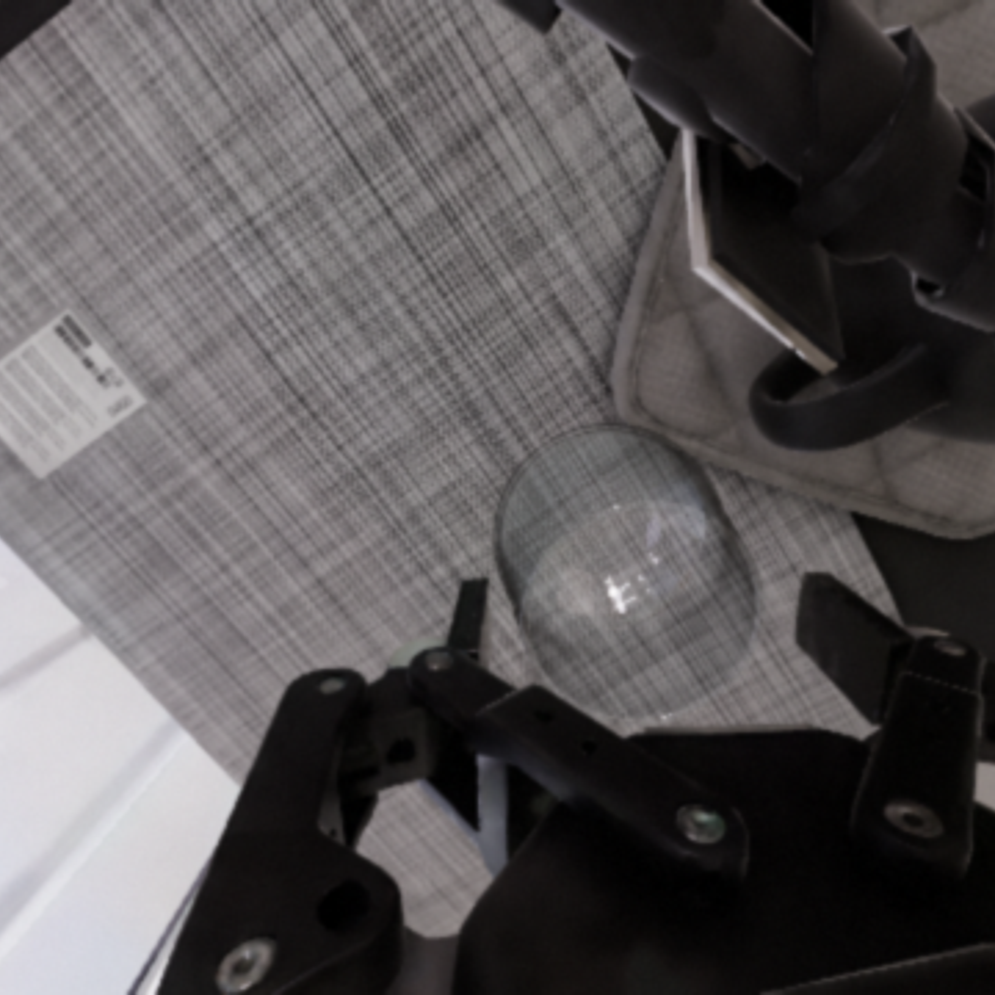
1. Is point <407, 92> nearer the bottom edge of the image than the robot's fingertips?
no
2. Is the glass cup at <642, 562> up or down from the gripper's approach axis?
down
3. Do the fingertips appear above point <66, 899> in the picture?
yes
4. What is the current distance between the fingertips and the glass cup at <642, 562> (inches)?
3.6
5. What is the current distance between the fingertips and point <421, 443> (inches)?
5.1
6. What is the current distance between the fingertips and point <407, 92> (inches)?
8.0
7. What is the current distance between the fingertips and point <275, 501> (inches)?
6.9
